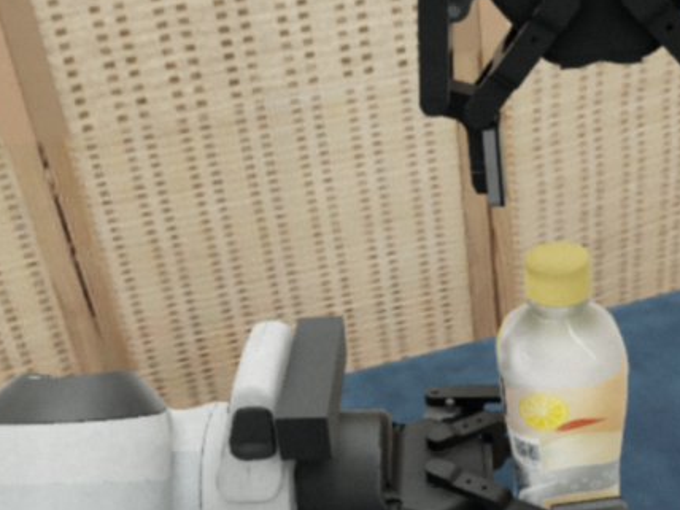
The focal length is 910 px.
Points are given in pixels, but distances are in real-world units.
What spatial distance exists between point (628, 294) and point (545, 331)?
90.6 cm

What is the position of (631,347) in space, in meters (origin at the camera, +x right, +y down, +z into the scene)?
(0.235, 0.074, 0.737)

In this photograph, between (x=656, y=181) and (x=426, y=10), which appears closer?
(x=426, y=10)

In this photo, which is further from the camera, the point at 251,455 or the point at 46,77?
the point at 46,77

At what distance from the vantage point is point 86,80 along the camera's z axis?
96.0 cm

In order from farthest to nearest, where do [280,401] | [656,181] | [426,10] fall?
[656,181]
[280,401]
[426,10]

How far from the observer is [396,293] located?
115.9 centimetres

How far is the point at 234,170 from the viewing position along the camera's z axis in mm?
1040

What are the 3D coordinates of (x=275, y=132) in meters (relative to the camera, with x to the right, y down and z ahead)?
(-0.073, -0.138, 1.032)

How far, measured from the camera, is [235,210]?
106.1 cm

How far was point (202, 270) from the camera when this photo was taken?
42.68 inches

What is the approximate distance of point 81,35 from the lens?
0.94 meters

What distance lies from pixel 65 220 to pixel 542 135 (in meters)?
0.57

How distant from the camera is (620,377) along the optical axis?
16.70 inches

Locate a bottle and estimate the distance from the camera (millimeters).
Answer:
[585,382], 421 millimeters

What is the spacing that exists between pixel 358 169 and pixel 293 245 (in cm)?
12.0

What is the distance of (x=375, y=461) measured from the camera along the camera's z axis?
0.46m

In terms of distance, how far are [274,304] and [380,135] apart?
9.64 inches
